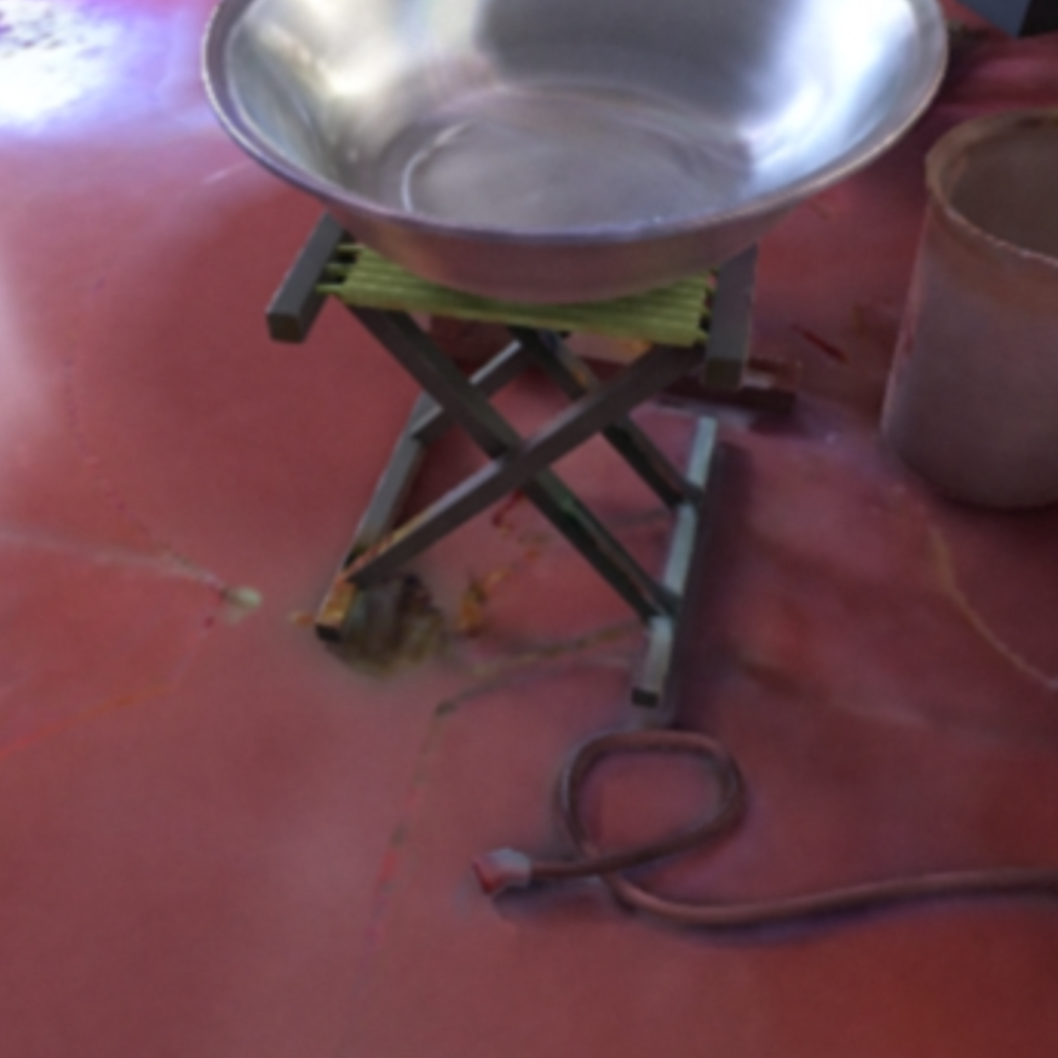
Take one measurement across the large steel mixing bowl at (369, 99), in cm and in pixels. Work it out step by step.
Actual size ~ 35.2 cm
Edges: (203, 81), (940, 81)
Size in the image = 940 - 203 = 737 px
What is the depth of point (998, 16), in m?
1.421
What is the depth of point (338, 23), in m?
0.669
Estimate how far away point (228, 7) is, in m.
0.607
